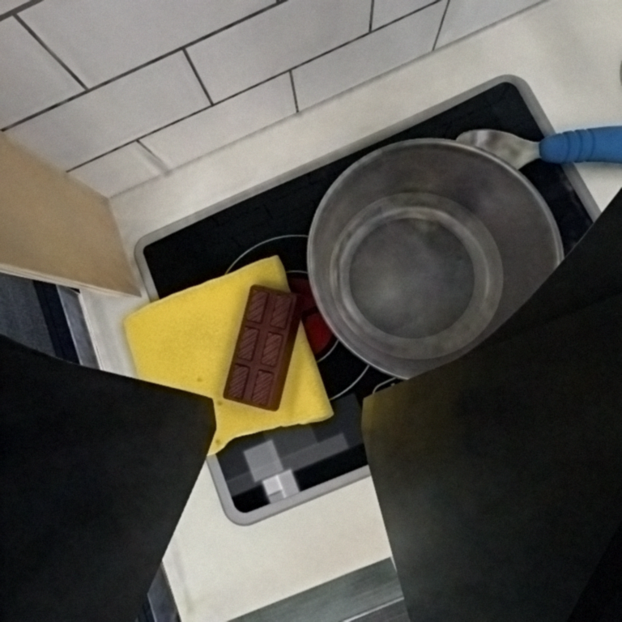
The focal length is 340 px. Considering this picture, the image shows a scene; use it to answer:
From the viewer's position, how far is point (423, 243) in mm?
207

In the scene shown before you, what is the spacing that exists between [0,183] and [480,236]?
0.242 meters

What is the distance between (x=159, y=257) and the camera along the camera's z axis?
0.221 metres

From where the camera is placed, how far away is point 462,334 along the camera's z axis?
0.196m

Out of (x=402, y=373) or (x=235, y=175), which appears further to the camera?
(x=235, y=175)

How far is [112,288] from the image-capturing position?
0.195 metres

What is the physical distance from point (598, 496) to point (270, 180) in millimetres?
226

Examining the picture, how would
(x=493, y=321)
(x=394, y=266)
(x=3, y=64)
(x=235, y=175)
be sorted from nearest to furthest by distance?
(x=3, y=64) < (x=493, y=321) < (x=394, y=266) < (x=235, y=175)

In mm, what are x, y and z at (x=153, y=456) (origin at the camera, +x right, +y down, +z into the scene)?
(-31, 29, 66)

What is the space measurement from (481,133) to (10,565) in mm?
260

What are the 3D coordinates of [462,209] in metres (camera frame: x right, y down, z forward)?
(0.089, -0.060, 0.199)

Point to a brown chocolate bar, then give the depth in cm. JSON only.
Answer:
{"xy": [270, 356], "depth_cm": 18.8}

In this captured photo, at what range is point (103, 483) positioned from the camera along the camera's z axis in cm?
5.2

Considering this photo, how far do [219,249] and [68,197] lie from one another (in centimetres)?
8.6

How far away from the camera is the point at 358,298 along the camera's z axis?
20.6 centimetres

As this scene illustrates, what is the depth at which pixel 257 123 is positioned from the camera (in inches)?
8.82

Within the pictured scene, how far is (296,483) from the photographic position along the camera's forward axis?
0.198 meters

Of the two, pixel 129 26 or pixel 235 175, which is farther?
pixel 235 175
